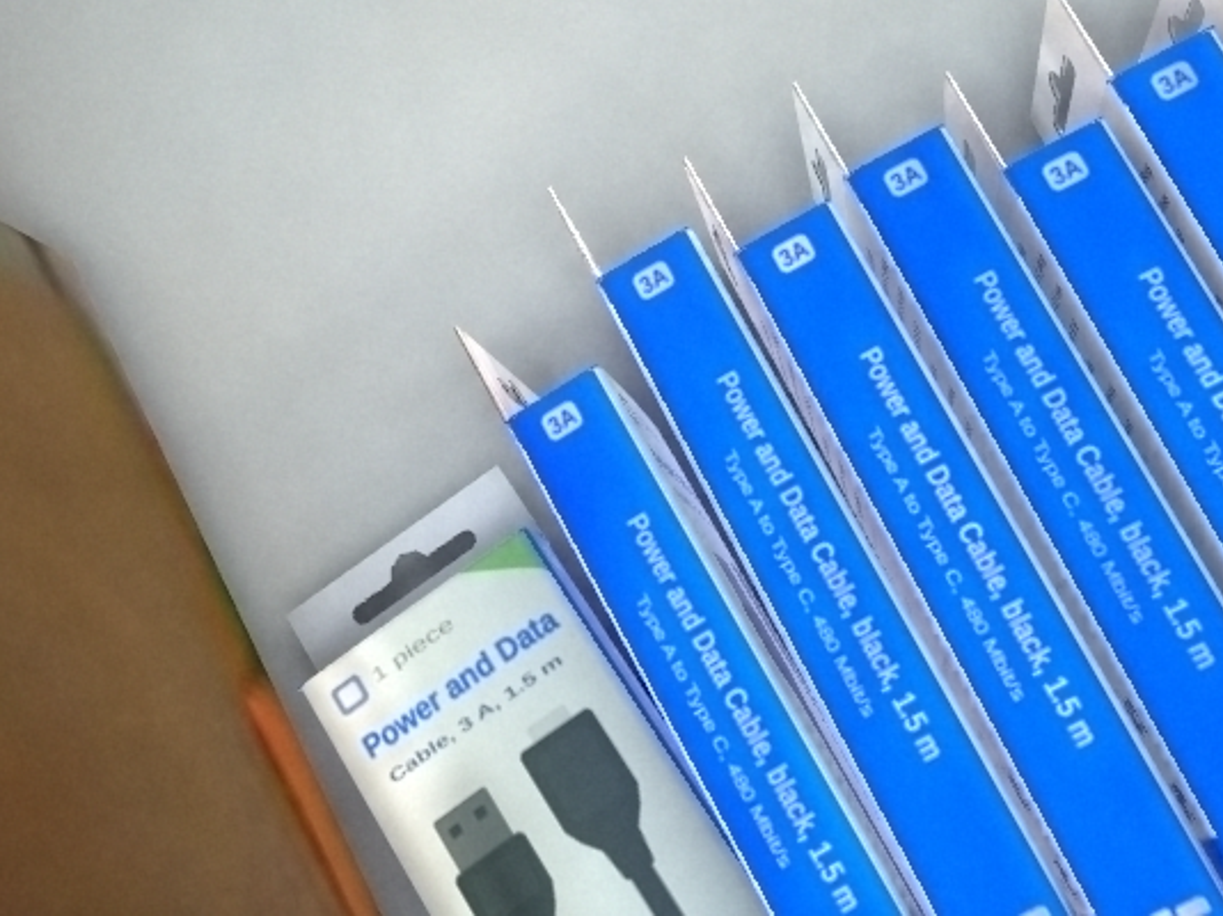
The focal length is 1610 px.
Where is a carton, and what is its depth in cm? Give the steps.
Position in the image: (729, 449)
Opposite edges: (753, 584), (858, 526)
Apparent size = sqrt((858 - 753)^2 + (584 - 526)^2) = 120 px
Physical size ≈ 2.3 cm
Depth = focal length * physical size / apparent size = 1610 * 2.3 / 120 = 30.9 cm
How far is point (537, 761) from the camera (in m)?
0.339
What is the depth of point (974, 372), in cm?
30.3
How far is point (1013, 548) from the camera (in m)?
0.293
